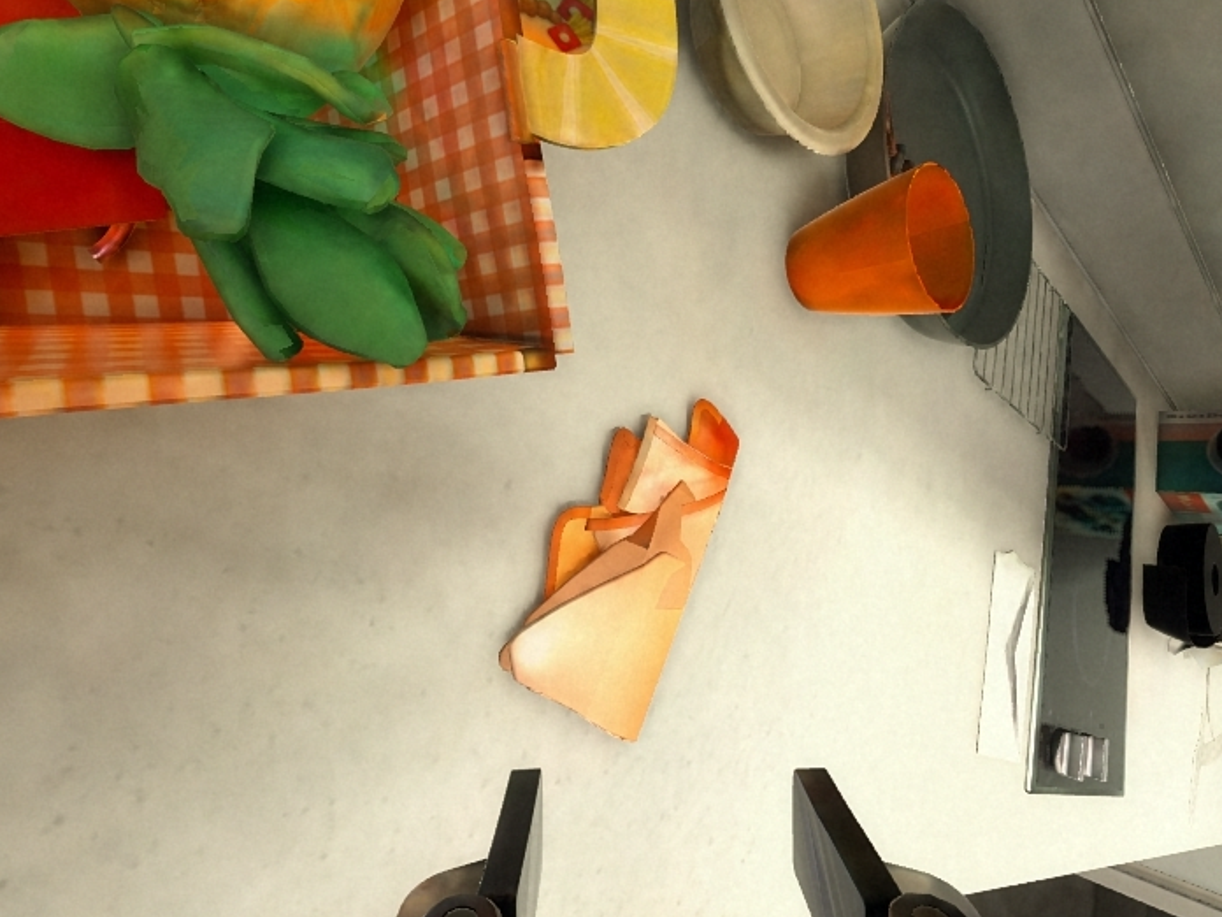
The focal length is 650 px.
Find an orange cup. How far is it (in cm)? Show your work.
Position in the image: (891, 262)
Endpoints: (853, 197), (911, 314)
Size in the image = sqrt((911 - 853)**2 + (314 - 197)**2) = 131 px
Physical size ~ 7.0 cm
Depth = focal length * physical size / size in the image = 650 * 7.0 / 131 = 34.7 cm
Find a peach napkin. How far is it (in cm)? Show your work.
Position in the image: (599, 589)
Endpoints: (564, 705), (667, 423)
Size in the image = sqrt((667 - 564)**2 + (705 - 423)**2) = 300 px
Physical size ~ 13.0 cm
Depth = focal length * physical size / size in the image = 650 * 13.0 / 300 = 28.2 cm
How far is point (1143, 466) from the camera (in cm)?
88.9
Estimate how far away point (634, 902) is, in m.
0.290
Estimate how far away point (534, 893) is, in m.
0.120
